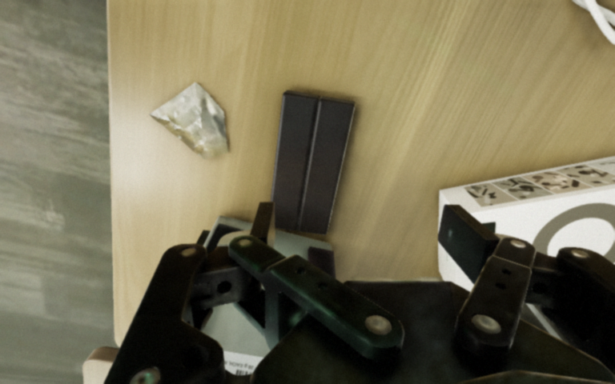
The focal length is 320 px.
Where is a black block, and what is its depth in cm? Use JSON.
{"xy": [306, 181], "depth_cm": 32.2}
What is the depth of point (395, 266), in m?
0.388
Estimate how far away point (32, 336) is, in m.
1.370
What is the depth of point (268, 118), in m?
0.308
